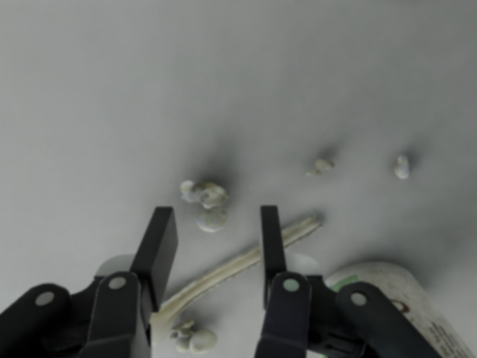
> Please estimate the fingertips' distance from the cream utensil located at (197, 288). Measure in cm. Number only.
5.6
> Which way is the point at (198, 116) from the fingertips, left or right, and how far in cm? Number only. Use signs: + is right.
-0.7
> what depth is the point at (24, 30) at
Measure in cm. Number only.
11.2
> Left or right: which way must the jaws travel to line up with the point at (24, 30)?
left
> How far is the point at (198, 116) in front of your fingers, counting only the gripper's forward direction in cm? Number only.
1.3
